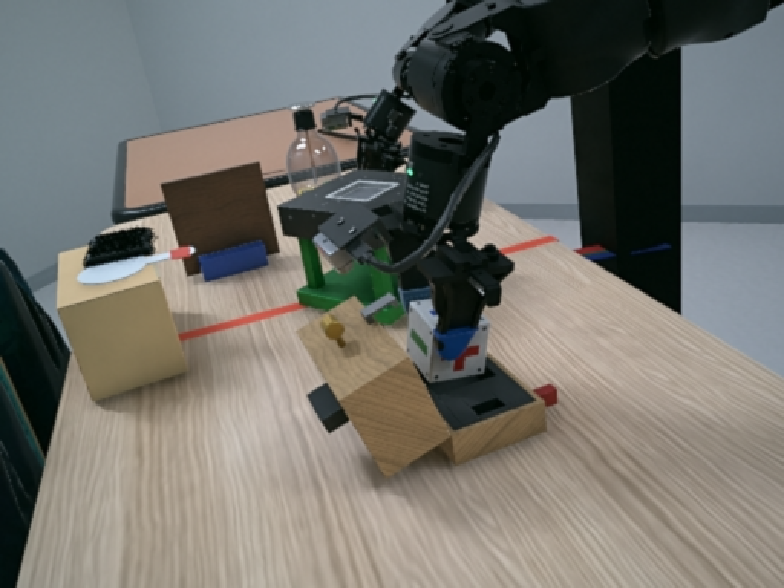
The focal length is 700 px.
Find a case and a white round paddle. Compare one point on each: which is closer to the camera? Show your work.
Case: at (499, 401), depth ≈ 51.8 cm
White round paddle: at (126, 270), depth ≈ 67.1 cm
Compare the depths: 51.8 < 67.1
Answer: case
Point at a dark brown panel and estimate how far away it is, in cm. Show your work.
Pixel: (209, 205)
Opposite edges: (173, 230), (269, 206)
Size in pixels = √((269 - 173)² + (230 - 206)²) = 99 px
Physical size ≈ 12.3 cm
Depth = focal length × physical size / size in pixels = 700 × 12.3 / 99 = 87.0 cm
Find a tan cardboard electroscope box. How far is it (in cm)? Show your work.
Pixel: (135, 354)
Opposite edges: (66, 330), (166, 298)
Size in pixels = √((166 - 66)² + (330 - 298)²) = 105 px
Physical size ≈ 9.0 cm
Depth = focal length × physical size / size in pixels = 700 × 9.0 / 105 = 60.0 cm
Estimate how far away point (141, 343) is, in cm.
65.3
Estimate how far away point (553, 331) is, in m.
0.655
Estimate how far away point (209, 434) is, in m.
0.583
